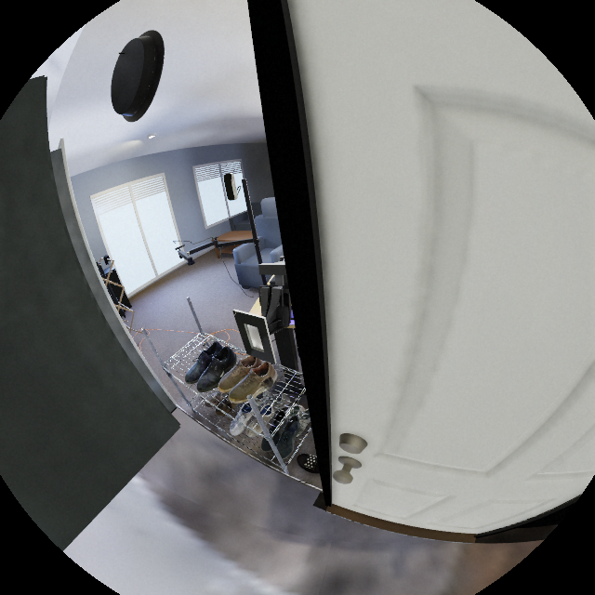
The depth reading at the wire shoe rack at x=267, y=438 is 90.9 centimeters.
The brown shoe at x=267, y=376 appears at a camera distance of 113.6 centimeters.
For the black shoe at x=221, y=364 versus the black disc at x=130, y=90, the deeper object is the black shoe.
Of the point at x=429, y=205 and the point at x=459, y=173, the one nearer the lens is the point at x=459, y=173.
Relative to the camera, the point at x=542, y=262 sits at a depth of 12.8 centimeters.
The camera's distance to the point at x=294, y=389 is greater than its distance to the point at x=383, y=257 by 147.4 centimeters.
